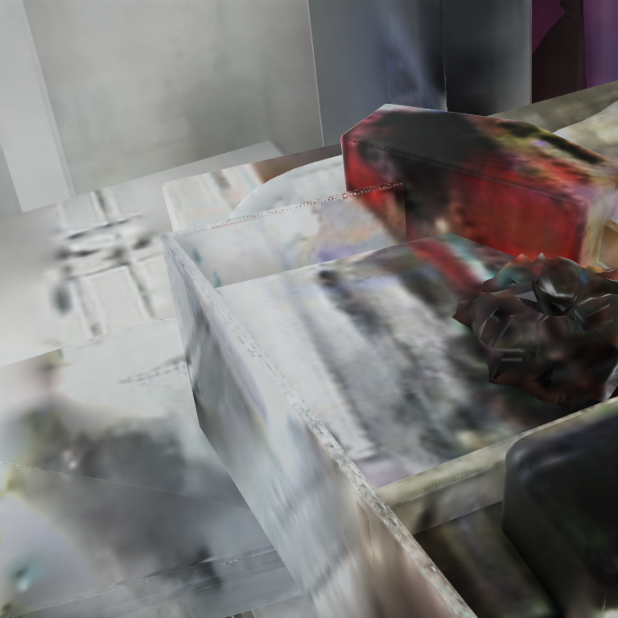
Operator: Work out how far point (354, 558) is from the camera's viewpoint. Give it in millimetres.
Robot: 260 mm.
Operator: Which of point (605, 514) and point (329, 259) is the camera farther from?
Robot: Point (329, 259).
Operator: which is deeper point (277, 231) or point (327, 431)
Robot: Point (277, 231).
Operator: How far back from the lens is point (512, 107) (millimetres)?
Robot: 649 mm.
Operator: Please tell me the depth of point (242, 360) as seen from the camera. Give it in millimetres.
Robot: 301 mm.
